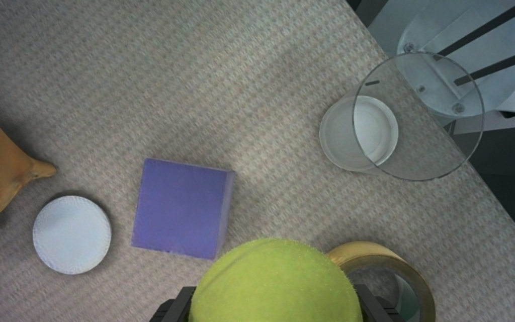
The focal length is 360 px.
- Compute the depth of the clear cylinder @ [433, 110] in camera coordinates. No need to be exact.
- Along the camera's viewing axis, the clear cylinder @ [433, 110] is 0.26 m out.
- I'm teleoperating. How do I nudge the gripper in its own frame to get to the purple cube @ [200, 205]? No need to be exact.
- The gripper-frame move from the fingertips to the purple cube @ [200, 205] is 0.06 m left, 0.02 m up and 0.14 m forward.
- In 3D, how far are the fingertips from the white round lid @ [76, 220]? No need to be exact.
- The straight-line distance between the gripper tips and the white round lid @ [76, 220] is 0.27 m.
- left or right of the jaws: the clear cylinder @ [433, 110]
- With the gripper as reference, the clear cylinder @ [433, 110] sits to the right.
